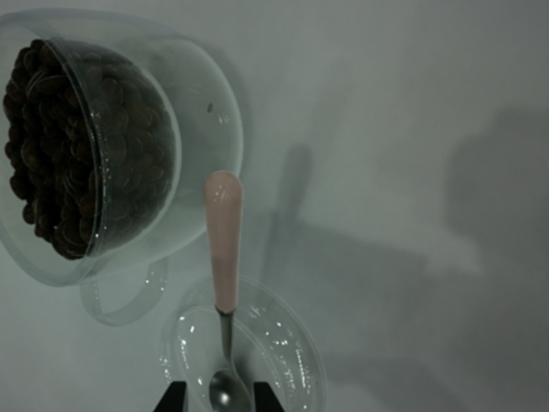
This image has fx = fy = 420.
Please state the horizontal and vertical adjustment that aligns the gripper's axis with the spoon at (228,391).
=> right 0.3 centimeters; down 8.6 centimeters
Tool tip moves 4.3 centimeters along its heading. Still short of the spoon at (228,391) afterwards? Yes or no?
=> yes
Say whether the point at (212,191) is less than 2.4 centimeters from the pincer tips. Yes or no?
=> no
